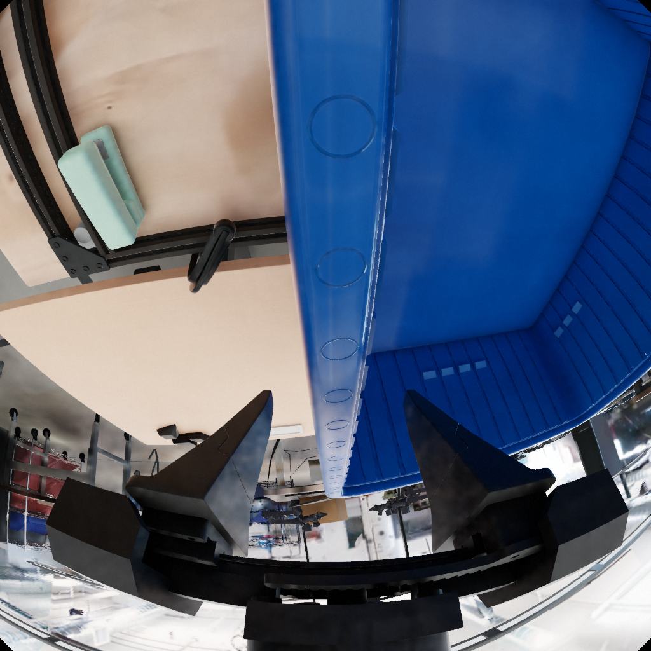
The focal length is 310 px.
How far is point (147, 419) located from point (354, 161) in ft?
2.818

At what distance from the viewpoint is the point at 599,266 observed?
311 millimetres

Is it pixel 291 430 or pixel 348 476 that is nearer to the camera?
pixel 348 476

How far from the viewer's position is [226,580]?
68 mm

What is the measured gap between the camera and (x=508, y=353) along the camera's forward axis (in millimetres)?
456

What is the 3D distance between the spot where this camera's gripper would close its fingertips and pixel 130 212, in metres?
0.243

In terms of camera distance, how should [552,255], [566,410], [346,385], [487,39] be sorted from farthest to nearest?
[566,410], [552,255], [487,39], [346,385]

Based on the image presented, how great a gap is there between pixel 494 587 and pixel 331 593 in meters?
0.051

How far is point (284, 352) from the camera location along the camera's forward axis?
1.696ft

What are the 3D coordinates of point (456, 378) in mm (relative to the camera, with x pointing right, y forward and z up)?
(196, 434, -79)

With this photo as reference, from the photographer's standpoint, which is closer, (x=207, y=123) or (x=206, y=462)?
(x=206, y=462)

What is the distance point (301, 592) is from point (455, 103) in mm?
321

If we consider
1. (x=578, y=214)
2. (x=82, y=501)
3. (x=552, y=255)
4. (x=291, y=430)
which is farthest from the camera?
(x=291, y=430)

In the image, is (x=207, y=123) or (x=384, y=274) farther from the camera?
(x=384, y=274)

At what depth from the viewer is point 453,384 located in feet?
1.403

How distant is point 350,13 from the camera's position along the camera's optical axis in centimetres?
2.8

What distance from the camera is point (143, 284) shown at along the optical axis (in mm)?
342

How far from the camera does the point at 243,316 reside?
42.5cm

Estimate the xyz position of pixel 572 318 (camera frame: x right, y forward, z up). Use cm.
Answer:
(38.8, 38.2, 1.1)

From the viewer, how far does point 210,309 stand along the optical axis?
1.315 feet

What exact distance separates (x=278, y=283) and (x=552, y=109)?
0.373m

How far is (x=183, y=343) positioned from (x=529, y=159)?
523 mm

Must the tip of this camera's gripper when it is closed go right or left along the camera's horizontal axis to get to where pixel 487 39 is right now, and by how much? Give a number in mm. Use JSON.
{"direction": "right", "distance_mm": 124}

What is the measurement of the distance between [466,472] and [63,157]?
297 mm

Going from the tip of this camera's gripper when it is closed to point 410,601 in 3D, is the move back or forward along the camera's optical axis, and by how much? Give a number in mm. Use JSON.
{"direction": "back", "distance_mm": 95}

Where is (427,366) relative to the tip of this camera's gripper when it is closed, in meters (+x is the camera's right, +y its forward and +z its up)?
(0.147, 0.305, -0.029)

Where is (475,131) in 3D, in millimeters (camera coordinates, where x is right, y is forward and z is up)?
(135, 218, 174)
